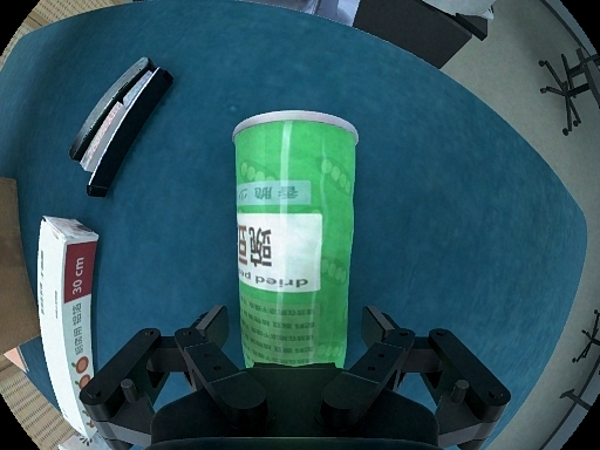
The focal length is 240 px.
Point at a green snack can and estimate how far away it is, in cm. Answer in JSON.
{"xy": [298, 190], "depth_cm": 9.8}
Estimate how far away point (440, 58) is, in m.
0.226
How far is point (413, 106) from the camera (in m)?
0.163
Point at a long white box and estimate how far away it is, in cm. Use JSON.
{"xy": [58, 241], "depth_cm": 11.9}
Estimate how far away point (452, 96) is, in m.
0.163
